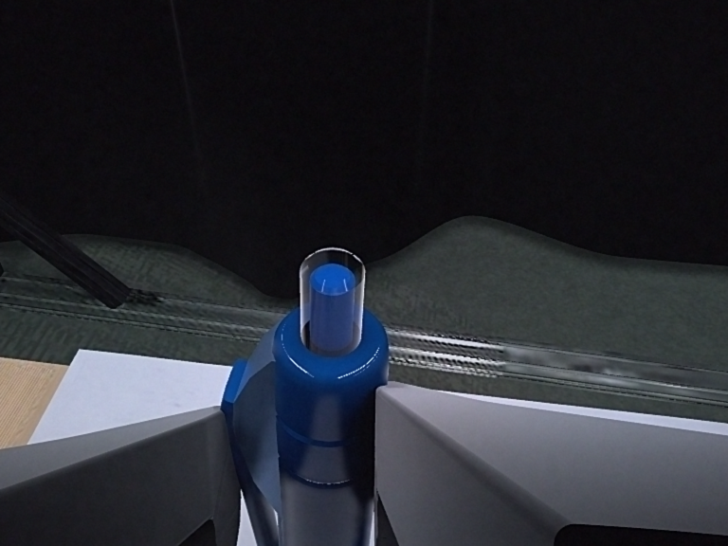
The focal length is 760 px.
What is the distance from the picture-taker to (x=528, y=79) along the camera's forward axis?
1386 millimetres

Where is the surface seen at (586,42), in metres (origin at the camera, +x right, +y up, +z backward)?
(0.383, 0.398, -1.309)

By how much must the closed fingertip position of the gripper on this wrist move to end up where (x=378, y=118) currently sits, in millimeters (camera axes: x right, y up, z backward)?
(32, 289, -1226)

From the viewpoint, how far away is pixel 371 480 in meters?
0.084

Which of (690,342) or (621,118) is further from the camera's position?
(690,342)

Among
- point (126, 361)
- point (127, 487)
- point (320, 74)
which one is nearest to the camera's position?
point (127, 487)

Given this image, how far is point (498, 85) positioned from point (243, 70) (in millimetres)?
514

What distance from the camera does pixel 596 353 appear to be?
1401 millimetres

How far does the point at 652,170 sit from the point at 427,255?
0.482 metres

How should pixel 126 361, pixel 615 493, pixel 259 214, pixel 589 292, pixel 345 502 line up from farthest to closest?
pixel 589 292 → pixel 259 214 → pixel 126 361 → pixel 345 502 → pixel 615 493

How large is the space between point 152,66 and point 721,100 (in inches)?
38.18

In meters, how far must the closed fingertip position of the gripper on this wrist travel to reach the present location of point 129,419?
0.473

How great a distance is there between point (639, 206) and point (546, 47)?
360mm

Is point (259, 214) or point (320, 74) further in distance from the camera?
point (259, 214)

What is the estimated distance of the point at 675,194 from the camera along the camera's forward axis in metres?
1.425

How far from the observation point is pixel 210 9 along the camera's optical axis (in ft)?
3.636

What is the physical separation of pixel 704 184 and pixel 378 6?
700 millimetres

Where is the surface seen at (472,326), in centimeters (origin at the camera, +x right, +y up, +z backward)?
(21.1, -10.4, -147.5)

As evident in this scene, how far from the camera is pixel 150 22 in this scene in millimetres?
1224

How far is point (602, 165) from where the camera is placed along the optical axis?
4.703 feet

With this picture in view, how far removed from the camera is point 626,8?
1242 millimetres

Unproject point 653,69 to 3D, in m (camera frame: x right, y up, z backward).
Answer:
(0.488, 0.342, -1.278)

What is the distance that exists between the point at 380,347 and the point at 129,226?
1567mm

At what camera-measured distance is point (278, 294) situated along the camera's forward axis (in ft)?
4.769

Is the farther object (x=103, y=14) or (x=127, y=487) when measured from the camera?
(x=103, y=14)

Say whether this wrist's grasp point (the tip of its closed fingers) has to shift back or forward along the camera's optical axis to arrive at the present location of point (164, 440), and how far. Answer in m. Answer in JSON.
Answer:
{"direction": "back", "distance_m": 0.031}

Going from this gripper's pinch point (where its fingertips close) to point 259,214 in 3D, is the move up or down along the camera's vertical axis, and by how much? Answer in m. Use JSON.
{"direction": "up", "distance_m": 0.123}
